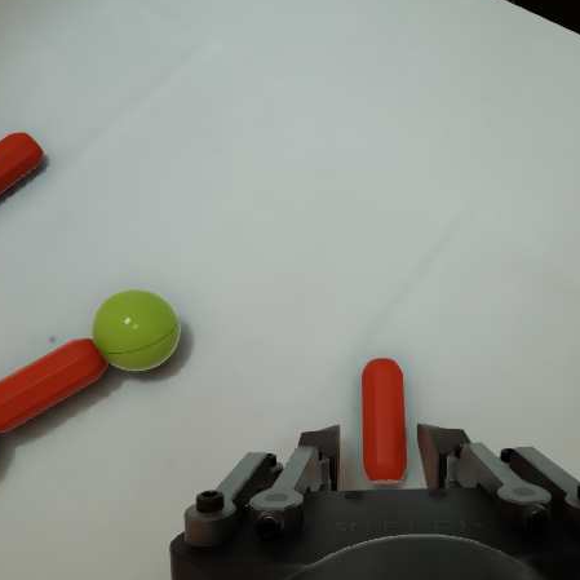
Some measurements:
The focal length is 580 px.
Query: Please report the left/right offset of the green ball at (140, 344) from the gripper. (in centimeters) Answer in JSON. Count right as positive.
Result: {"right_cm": -9.5}
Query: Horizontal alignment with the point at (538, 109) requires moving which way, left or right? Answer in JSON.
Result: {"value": "right"}
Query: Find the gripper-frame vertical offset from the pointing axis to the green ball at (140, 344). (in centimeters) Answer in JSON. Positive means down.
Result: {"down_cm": -3.5}
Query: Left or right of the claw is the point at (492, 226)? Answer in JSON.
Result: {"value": "right"}
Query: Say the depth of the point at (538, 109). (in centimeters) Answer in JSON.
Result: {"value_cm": 32.4}
